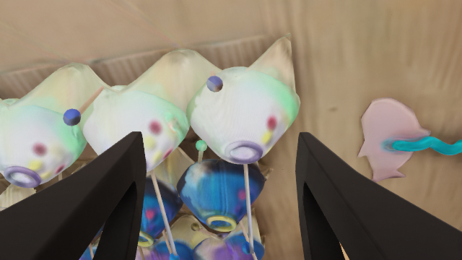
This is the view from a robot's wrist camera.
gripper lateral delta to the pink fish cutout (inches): right by 3.3
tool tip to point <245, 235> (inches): 5.8
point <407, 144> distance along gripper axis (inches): 3.5
